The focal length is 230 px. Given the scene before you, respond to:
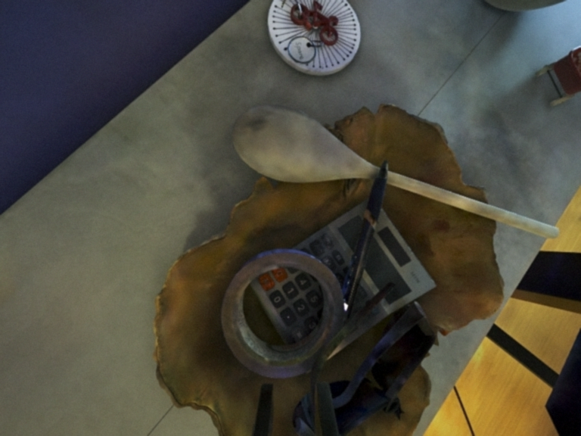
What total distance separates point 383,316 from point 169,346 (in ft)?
0.59

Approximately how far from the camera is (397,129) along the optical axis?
22.0cm

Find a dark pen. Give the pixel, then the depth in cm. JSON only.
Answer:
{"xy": [355, 277], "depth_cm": 19.1}

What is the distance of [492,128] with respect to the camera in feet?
0.94

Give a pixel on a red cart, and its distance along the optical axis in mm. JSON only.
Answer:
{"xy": [570, 62], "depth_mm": 259}

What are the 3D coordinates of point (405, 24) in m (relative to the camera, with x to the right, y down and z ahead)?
(0.138, -0.233, 0.279)

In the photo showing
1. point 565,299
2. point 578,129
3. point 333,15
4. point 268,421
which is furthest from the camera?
point 565,299

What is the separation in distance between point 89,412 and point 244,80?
0.34 meters

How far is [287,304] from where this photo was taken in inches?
8.16

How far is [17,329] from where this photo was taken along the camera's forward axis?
7.71 inches

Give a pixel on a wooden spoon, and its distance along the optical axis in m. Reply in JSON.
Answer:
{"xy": [270, 141], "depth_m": 0.192}

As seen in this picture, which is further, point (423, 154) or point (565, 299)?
point (565, 299)

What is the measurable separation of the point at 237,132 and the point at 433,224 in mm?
200

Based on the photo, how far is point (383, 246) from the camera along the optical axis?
0.693 feet

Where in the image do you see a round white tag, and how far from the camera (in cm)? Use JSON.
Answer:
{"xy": [305, 47], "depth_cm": 24.6}

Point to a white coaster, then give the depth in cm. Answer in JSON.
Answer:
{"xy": [349, 35], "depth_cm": 25.7}

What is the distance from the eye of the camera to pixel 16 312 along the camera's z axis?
19.7cm

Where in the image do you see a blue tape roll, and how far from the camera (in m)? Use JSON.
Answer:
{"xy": [296, 356], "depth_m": 0.181}

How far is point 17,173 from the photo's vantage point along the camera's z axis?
19.7 cm

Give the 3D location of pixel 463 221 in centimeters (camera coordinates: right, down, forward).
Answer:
(16.2, 0.3, 21.7)

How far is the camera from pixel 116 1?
16.9 cm

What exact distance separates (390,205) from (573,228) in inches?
67.88

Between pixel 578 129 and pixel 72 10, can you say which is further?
pixel 578 129
